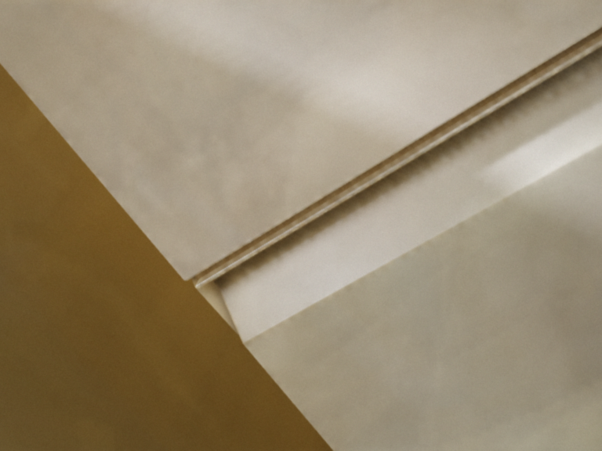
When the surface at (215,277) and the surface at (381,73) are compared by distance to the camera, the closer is the surface at (381,73).
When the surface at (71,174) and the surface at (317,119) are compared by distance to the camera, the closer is the surface at (317,119).
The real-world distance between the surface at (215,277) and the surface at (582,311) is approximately 12.6 cm.
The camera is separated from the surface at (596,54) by 25.1 cm.
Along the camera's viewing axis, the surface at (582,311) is 27.6 cm out.
